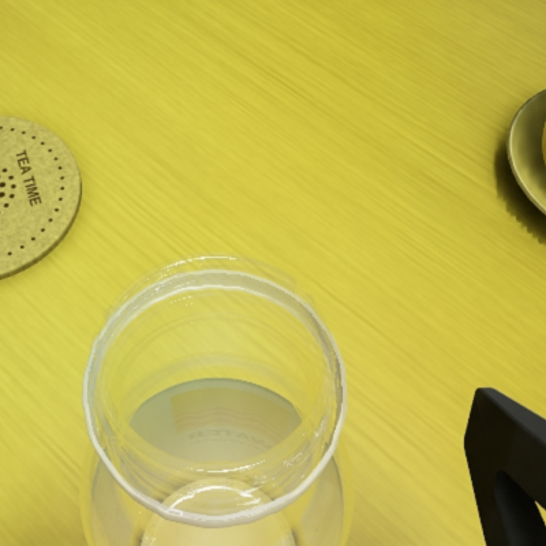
the clear bottle along-axis offset from the gripper tips: 73 millimetres
remaining fingertip advance to the brown cork coaster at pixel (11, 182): 215 millimetres
fingertip plane to the spot at pixel (127, 275): 177 millimetres
pre-approach gripper alignment for the clear bottle: left by 4 millimetres and down by 76 millimetres
L/R of the brown cork coaster w.r.t. gripper: left
side offset from the gripper to the spot at pixel (8, 73): left by 112 millimetres
fingertip distance (the spot at pixel (81, 60)): 301 millimetres
TCP to the spot at pixel (8, 73) along tool axis: 284 millimetres
